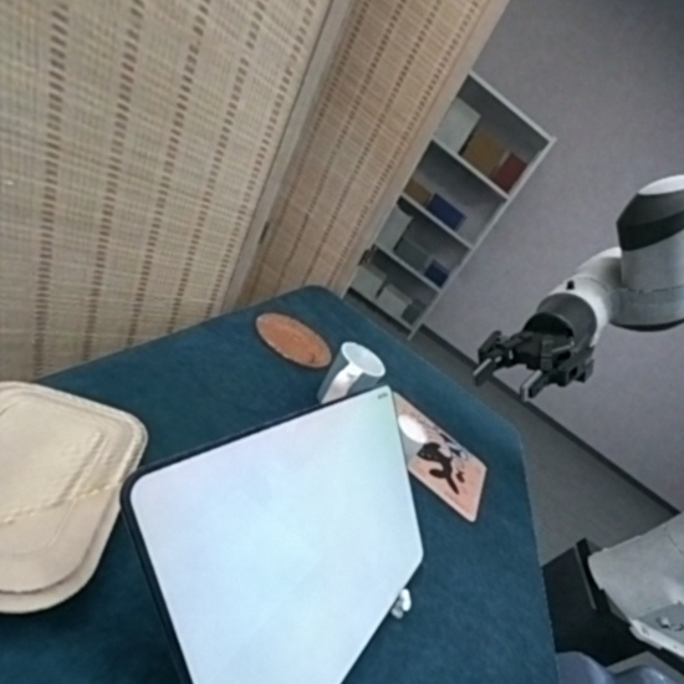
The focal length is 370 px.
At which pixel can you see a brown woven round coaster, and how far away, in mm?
(301, 346), 727 mm

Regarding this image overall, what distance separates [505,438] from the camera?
0.894 metres

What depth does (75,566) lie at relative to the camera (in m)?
0.228

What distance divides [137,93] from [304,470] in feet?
1.725

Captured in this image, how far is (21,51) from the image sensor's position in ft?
1.625

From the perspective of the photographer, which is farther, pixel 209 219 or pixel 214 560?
pixel 209 219

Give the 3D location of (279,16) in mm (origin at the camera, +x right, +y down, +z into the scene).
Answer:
(-73, -388, 615)

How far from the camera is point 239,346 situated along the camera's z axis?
2.079 ft

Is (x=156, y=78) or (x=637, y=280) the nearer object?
(x=637, y=280)

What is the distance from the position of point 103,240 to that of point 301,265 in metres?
0.551

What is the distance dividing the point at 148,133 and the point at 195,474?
20.98 inches

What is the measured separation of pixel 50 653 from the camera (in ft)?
0.708

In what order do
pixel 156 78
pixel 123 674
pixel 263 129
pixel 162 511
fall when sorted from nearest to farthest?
pixel 162 511
pixel 123 674
pixel 156 78
pixel 263 129

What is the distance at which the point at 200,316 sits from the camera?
0.801 meters

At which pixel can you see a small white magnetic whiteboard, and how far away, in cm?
(325, 567), 26.2 cm

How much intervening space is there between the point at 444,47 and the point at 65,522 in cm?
104.5

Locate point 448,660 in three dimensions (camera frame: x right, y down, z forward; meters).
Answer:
(0.115, 0.351, 0.319)

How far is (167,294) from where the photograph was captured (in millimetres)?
733

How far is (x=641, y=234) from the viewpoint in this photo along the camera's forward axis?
46.4cm
